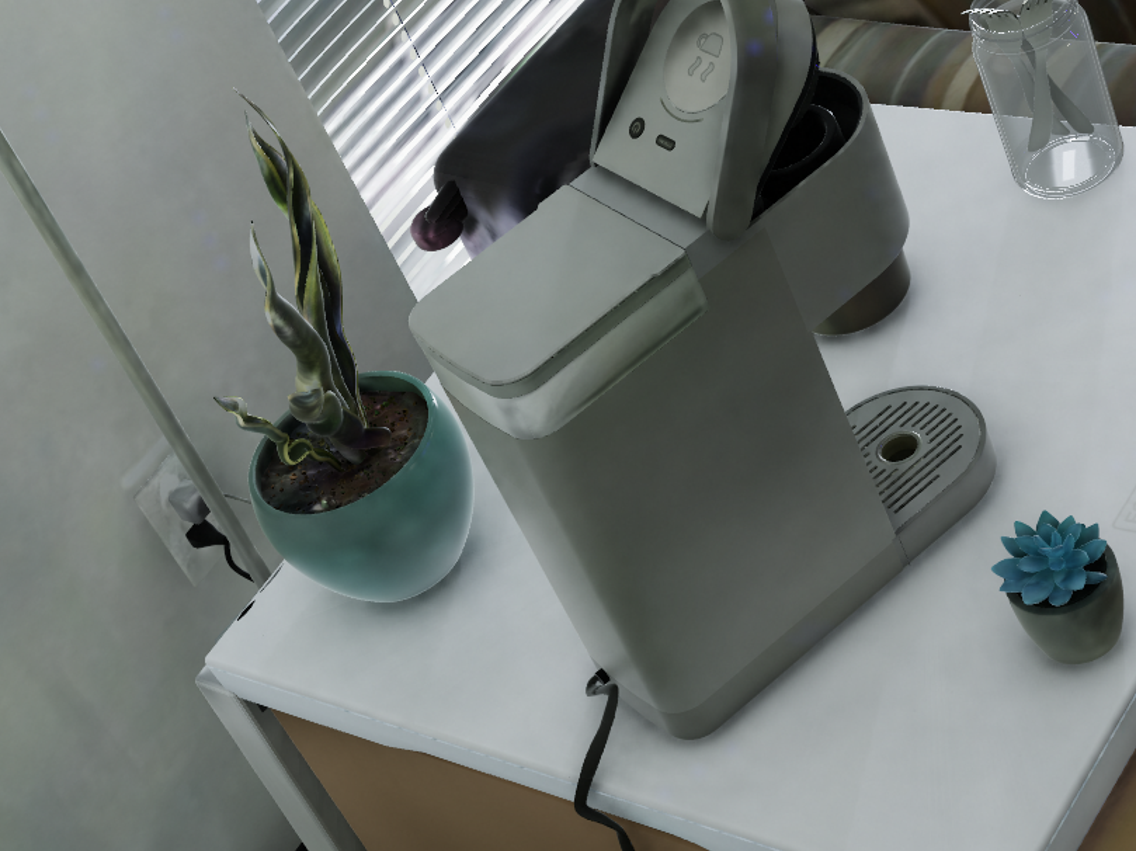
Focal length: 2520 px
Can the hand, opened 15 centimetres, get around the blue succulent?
yes

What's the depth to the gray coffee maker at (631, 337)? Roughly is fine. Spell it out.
one hundred twenty-nine centimetres

